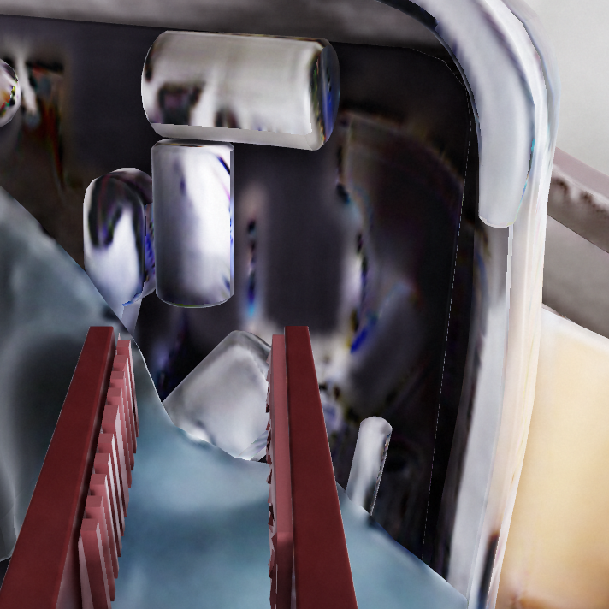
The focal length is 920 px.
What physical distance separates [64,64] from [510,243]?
4.66 inches

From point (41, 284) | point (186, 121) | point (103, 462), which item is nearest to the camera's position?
point (103, 462)

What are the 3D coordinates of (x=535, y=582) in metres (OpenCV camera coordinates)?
(0.057, 0.069, 0.229)

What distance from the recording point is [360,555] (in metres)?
0.189

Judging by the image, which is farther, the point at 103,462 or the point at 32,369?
the point at 32,369

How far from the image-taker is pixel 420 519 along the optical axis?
22.3 cm

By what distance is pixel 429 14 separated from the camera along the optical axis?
154 mm

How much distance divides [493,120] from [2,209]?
11.3 cm

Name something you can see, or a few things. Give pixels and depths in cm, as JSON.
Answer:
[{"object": "metal bar", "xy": [367, 437], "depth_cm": 18.9}, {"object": "socket", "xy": [201, 235], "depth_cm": 19.5}]

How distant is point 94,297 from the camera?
207 mm

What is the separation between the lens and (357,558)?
18.9 cm

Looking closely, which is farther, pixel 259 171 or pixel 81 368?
pixel 259 171

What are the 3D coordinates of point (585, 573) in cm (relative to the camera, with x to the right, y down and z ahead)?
(6.7, 6.4, 22.1)

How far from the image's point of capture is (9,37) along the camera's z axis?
22.3 cm

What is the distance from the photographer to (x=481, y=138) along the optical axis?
6.23 inches

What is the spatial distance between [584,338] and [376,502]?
64mm

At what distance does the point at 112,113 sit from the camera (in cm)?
21.9
